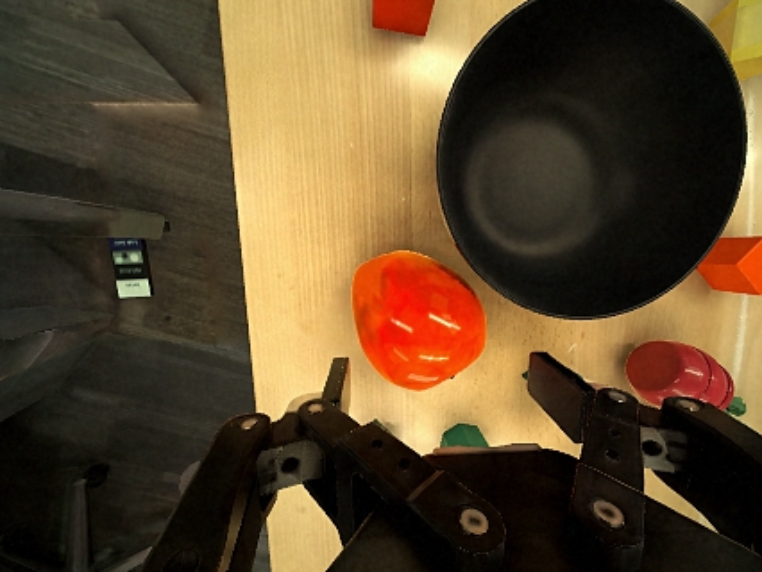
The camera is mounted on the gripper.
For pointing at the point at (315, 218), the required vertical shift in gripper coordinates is up.
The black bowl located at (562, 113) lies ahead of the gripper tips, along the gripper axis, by 0.081 m.
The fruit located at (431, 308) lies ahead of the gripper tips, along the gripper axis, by 0.007 m.
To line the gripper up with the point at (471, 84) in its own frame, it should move 0.027 m right and 0.148 m up.
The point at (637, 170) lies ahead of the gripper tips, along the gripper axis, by 0.067 m.
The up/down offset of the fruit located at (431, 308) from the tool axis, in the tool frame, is 0.027 m up.
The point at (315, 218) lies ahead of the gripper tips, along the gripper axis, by 0.081 m.
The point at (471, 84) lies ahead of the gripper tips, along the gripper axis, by 0.046 m.
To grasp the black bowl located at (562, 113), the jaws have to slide right.
